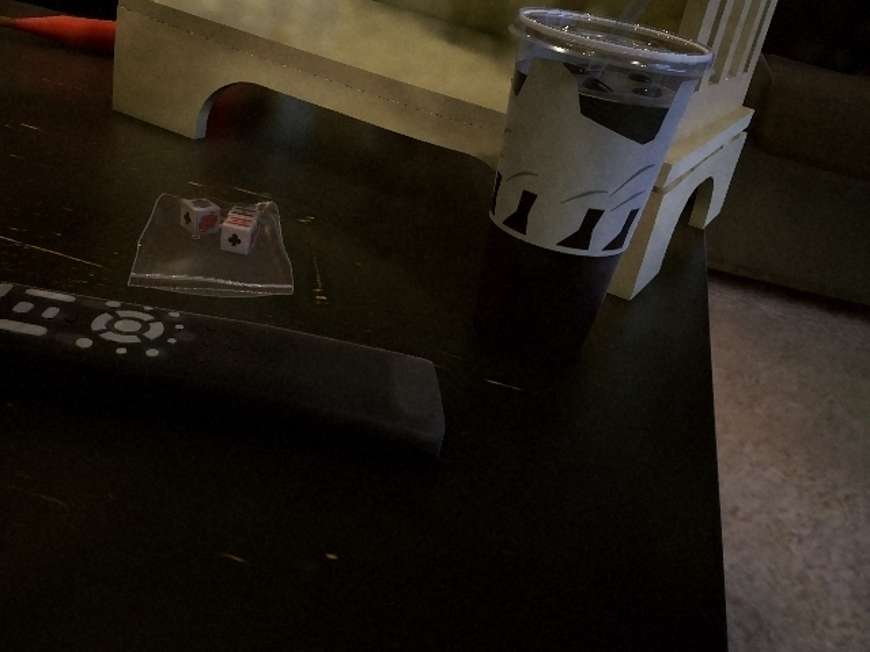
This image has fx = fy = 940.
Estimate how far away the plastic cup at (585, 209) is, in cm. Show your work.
Real size ≈ 7.0 cm
Edges: (493, 190), (637, 221)
Size in pixels = √((637 - 493)² + (221 - 190)²) = 147 px
Distance = focal length · real size / size in pixels = 940 · 7.0 / 147 = 44.8 cm
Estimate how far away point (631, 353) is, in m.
0.495
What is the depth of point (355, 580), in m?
0.299
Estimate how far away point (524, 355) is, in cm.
46.7
